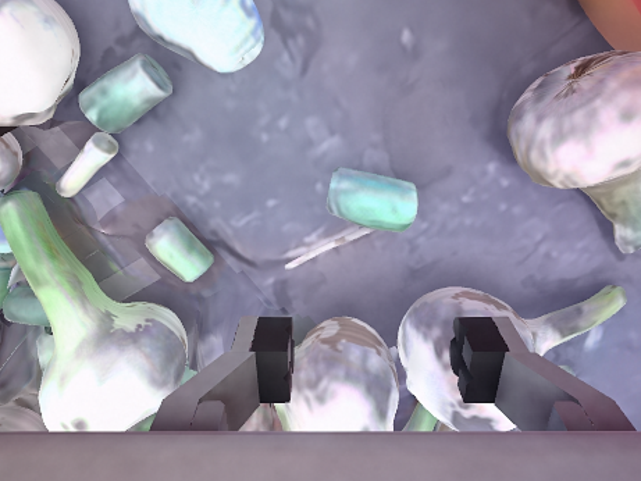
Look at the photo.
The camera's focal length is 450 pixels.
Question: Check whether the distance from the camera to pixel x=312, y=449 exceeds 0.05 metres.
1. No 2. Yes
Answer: 2

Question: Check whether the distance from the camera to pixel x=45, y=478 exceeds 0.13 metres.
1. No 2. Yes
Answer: 1

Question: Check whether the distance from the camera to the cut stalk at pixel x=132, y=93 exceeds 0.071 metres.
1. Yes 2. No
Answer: 1

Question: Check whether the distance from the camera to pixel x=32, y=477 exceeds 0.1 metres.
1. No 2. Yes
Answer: 1

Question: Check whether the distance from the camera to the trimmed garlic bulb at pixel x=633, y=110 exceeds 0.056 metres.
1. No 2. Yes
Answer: 2

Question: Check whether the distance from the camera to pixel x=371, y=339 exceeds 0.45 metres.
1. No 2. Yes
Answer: 1

